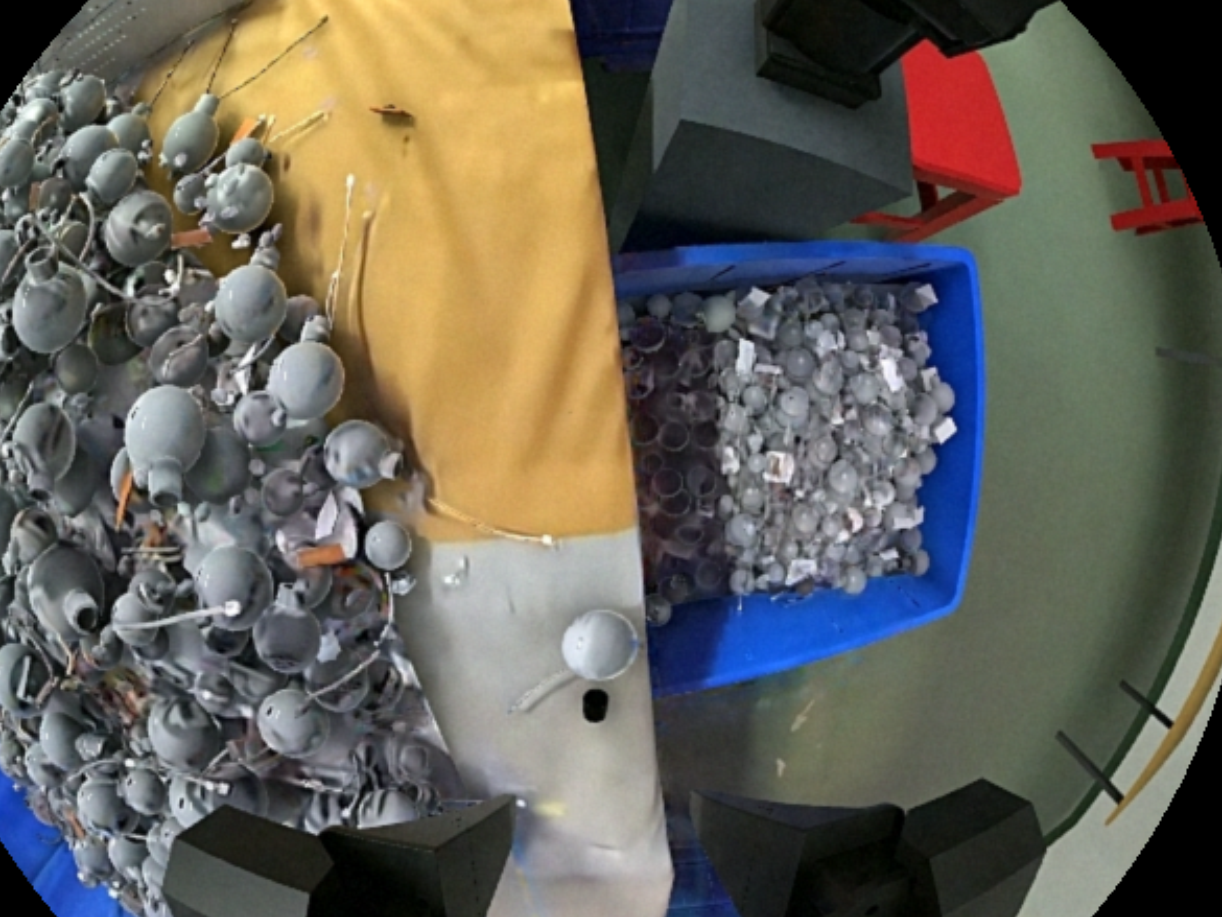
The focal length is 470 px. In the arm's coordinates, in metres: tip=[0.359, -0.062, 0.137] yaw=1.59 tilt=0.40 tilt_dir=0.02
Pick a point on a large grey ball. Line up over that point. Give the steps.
Large grey ball: pixel (600, 640)
Spot straight below the gripper: (596, 672)
Gap right in the image ≈ 0.001 m
Gap up in the image ≈ 0.016 m
Image right, in the arm's axes = (cos(yaw), sin(yaw)) = (cos(1.59), sin(1.59)) = (-0.019, 1.000)
Image up, in the arm's axes = (-sin(yaw), cos(yaw)) = (-1.000, -0.019)
Move = gap right * image right + gap up * image up = 0.001 * (-0.019, 1.000) + 0.016 * (-1.000, -0.019) = (-0.016, 0.001) m
New position = tip + move = (0.359, -0.062) + (-0.016, 0.001) = (0.343, -0.061) m
Length of the move = sqrt((-0.016)^2 + 0.001^2) = 0.016 m
Lined up to begin with (within 0.02 m)? 0.016 < 0.02, so yes
